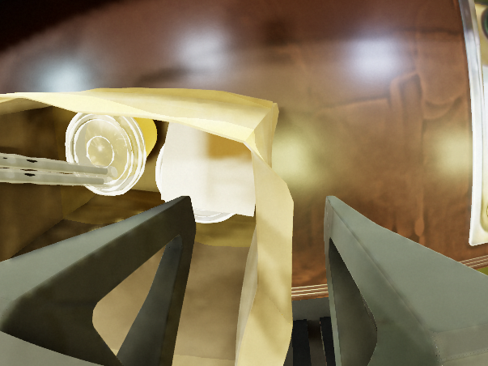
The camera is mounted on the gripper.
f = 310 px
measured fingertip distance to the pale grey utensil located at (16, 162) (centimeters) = 17.8
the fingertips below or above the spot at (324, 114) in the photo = below
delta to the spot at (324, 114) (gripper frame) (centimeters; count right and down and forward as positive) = +4.9, +4.4, +24.1
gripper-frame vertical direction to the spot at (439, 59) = up
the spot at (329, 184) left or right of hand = right
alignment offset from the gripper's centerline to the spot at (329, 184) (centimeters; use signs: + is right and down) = +5.5, +11.7
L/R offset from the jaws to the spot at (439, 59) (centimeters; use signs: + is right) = +18.8
